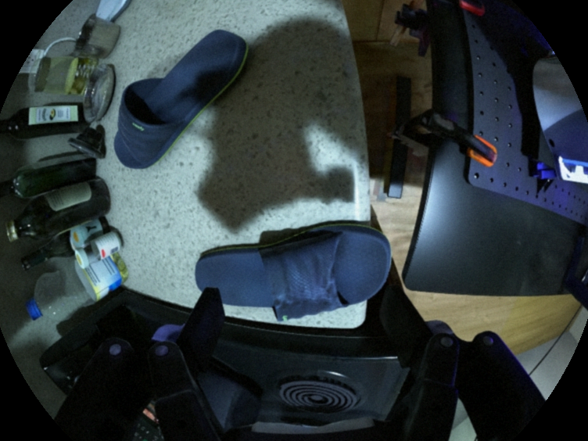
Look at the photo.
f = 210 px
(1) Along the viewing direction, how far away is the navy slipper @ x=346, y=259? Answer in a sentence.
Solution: The depth is 0.234 m.
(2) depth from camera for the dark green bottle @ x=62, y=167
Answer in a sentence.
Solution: Its depth is about 0.242 m.
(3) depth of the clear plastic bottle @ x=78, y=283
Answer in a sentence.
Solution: The clear plastic bottle @ x=78, y=283 sits about 0.266 m away.
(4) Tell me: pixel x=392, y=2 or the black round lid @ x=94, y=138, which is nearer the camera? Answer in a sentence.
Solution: The black round lid @ x=94, y=138 sits closer.
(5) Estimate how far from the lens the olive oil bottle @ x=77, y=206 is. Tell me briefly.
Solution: Maybe 0.256 m.
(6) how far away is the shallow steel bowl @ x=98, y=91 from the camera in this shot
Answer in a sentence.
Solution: I'd estimate 0.269 m.
